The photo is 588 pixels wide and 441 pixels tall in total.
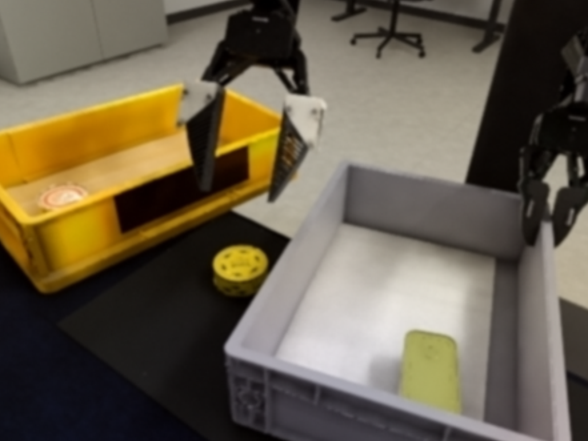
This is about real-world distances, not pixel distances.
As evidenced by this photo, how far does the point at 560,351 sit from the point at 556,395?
0.05 metres

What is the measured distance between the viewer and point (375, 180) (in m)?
0.74

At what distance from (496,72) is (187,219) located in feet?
2.16

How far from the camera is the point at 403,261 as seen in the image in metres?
0.72

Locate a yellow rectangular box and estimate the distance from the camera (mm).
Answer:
(148, 213), 727 mm

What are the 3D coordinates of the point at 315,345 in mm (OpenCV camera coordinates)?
(26, 149, 591)

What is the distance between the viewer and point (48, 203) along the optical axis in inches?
30.42

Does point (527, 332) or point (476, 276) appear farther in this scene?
point (476, 276)

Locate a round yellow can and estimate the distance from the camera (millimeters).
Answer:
(232, 272), 659 millimeters

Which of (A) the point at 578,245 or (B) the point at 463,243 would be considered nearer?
(B) the point at 463,243

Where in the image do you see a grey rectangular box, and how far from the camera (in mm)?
(251, 360), 445 mm

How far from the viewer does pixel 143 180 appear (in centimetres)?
68.9

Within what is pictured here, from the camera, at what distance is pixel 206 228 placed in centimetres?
78.4

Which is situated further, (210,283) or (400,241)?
(400,241)

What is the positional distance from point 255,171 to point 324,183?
152.4 centimetres

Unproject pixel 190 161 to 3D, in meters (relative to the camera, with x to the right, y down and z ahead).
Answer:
(-0.152, -0.086, 0.735)

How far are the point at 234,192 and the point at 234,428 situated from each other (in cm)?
41.2

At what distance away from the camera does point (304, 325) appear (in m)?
0.62

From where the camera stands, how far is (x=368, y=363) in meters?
0.57

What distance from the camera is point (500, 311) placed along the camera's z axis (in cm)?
64.5
